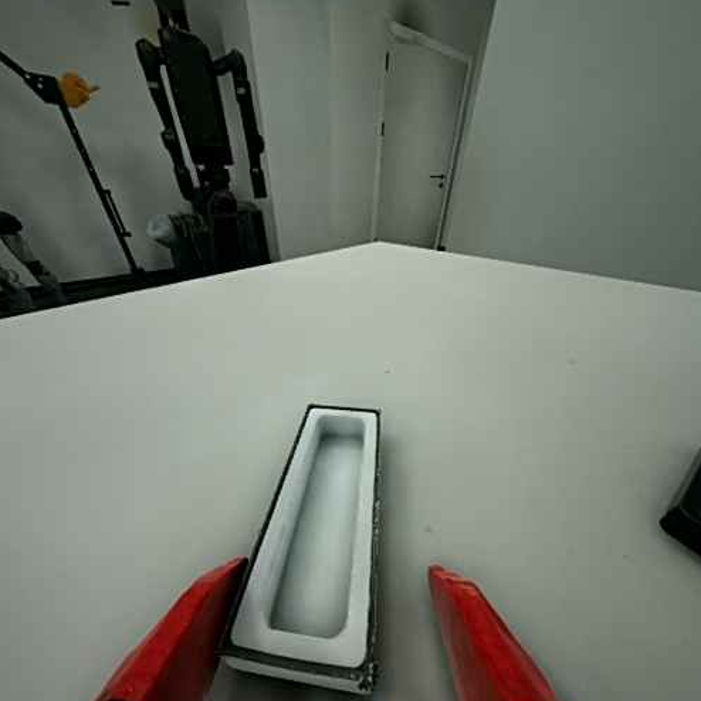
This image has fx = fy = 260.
Query: Could you estimate how far the surface at (46,551) is from the camera? I need it in millimeters. Tell me briefly.
Result: 116 mm, roughly.
Query: Which is nearest the camera out of the surface at (484,163) and the open box at (312,555)? Tell me briefly.
Result: Going with the open box at (312,555).
Query: i need the depth for the surface at (623,16)
I need it in millimeters. Answer in a sentence.
Result: That's 583 mm.
Query: How far away from the viewer does the surface at (412,308) sit? I need it in millimeters. Tell me briefly.
Result: Close to 350 mm.
Query: Tell me how far into the scene the surface at (234,223) sits, measured from the camera. I need it in millimeters. Tell me briefly.
Result: 1469 mm, roughly.
Query: Taking depth into account, what's the distance between the open box at (312,555) and the surface at (46,551)? I need it in millimeters. Tell me briefly.
Result: Straight line: 122 mm.
Query: How far is the surface at (176,351) from me, looking through this camera? I need it in millimeters. Answer in a sentence.
Result: That's 258 mm.
